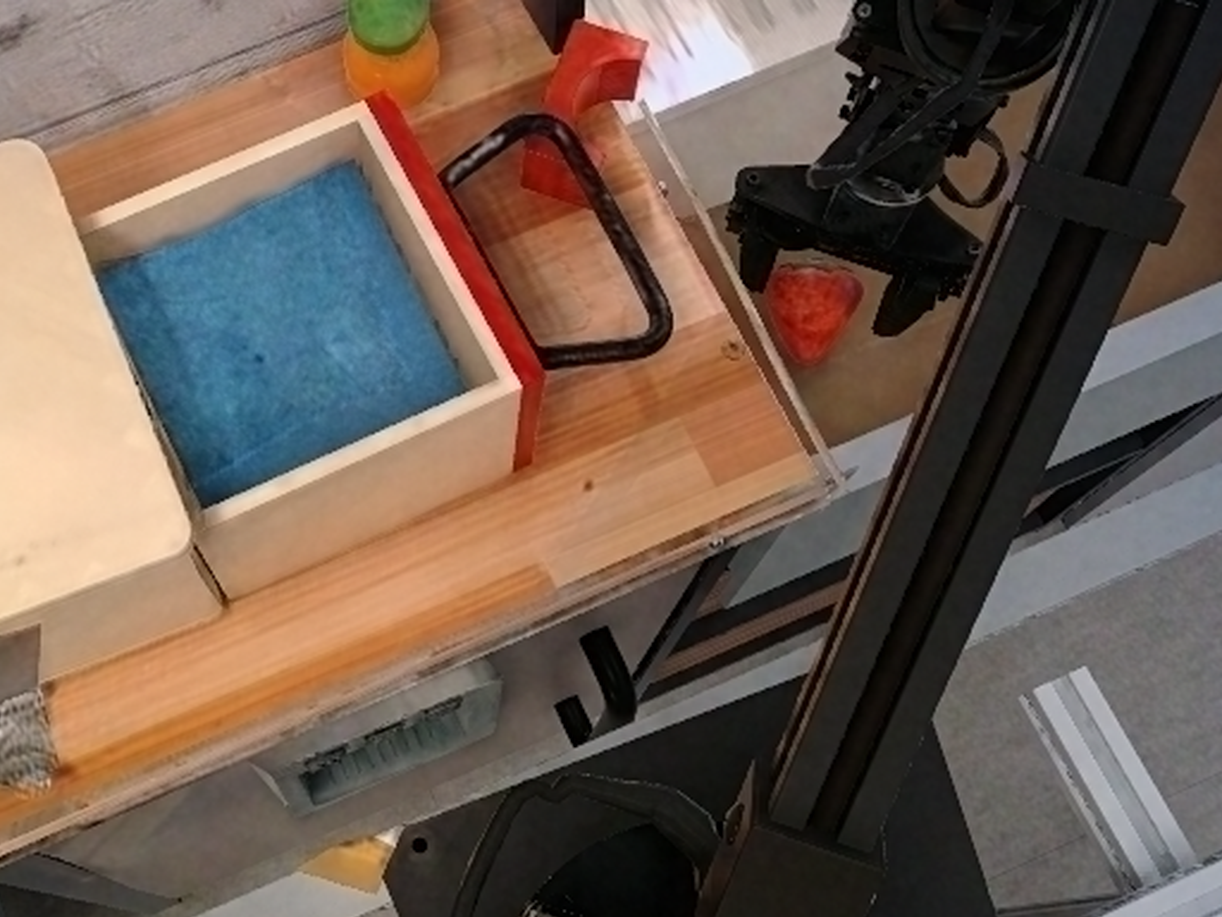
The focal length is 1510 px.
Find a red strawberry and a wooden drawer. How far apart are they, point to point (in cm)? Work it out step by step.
Red strawberry: at (826, 290), depth ~ 64.3 cm
Wooden drawer: at (316, 533), depth ~ 51.2 cm
Difference across the image ~ 23.3 cm
Depth difference = 64.3 - 51.2 = 13.1 cm
Distance = sqrt(difference across the image**2 + depth difference**2) = sqrt(23.3**2 + 13.1**2) = 26.7 cm
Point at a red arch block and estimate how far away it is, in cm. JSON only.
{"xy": [602, 60], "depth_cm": 57.2}
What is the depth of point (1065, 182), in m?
0.234
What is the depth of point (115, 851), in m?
0.735
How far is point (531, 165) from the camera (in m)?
0.571
